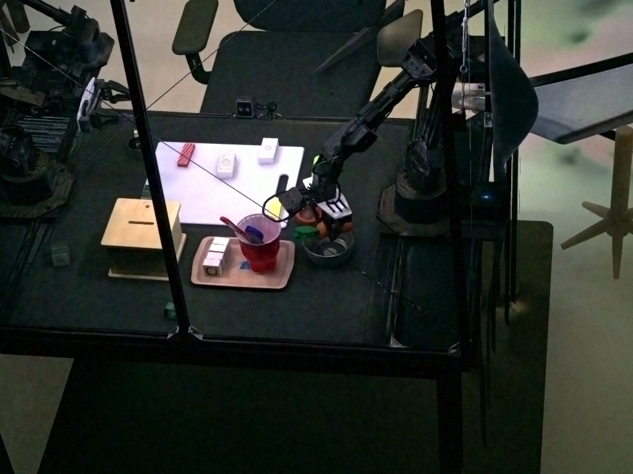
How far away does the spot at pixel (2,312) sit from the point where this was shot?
around 3.54m
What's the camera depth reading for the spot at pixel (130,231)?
around 3.56m
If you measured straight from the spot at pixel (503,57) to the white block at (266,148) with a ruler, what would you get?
around 0.66m
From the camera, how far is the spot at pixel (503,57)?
around 3.48m
